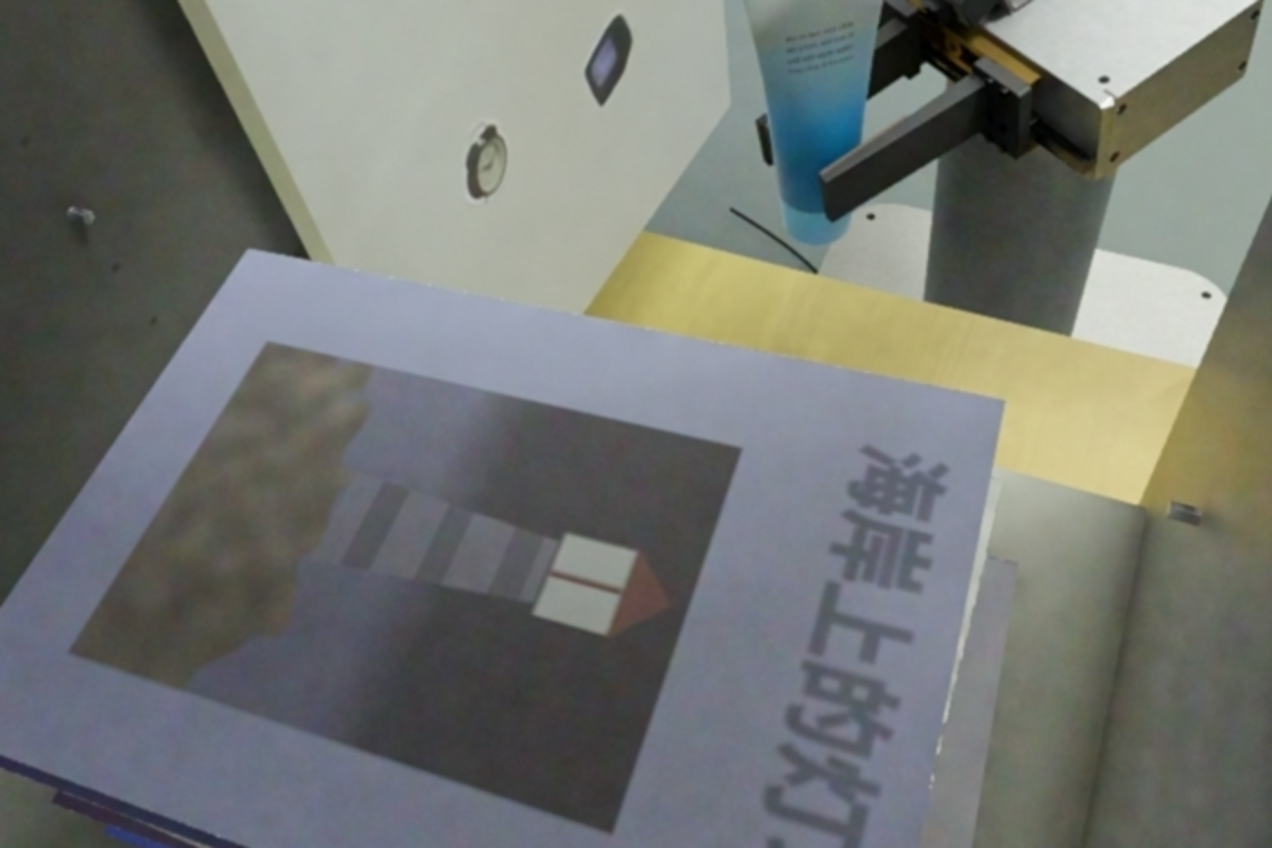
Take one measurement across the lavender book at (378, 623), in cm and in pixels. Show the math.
Real size: about 25.0 cm
Edge pixels: (37, 555), (940, 735)
Size in pixels = sqrt((940 - 37)^2 + (735 - 555)^2) = 921 px
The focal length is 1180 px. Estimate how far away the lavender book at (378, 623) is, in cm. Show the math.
Depth = focal length * real size / size in pixels = 1180 * 25.0 / 921 = 32.0 cm
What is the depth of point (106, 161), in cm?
42.4
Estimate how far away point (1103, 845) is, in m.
0.313
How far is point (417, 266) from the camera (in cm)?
58.1
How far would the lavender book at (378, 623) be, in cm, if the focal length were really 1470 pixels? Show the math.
Depth = focal length * real size / size in pixels = 1470 * 25.0 / 921 = 39.9 cm
